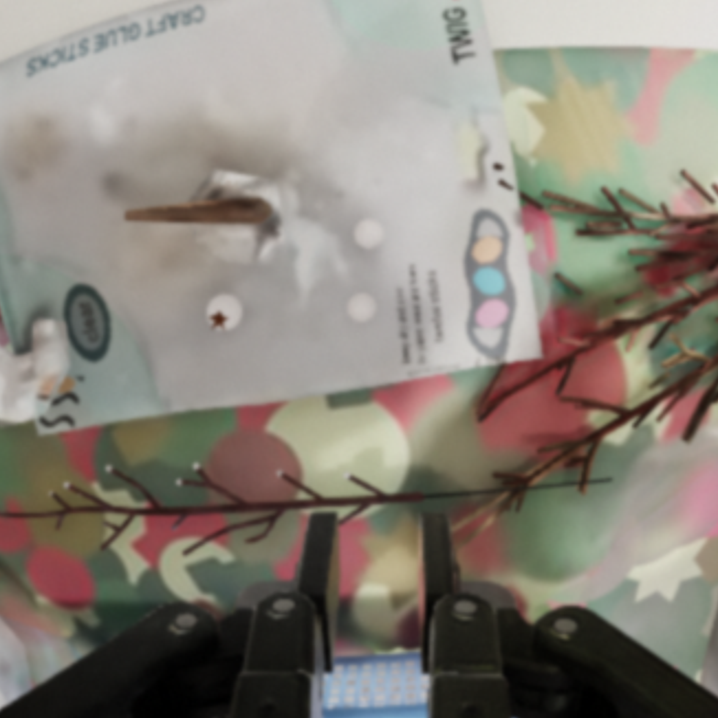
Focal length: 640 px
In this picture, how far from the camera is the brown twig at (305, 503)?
Approx. 24.3 centimeters

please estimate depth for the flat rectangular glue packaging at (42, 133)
Approx. 20.2 centimeters

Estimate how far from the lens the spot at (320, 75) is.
Approx. 19.8 centimeters

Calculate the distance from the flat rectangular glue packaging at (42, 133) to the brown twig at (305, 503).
Approx. 17.0 centimeters

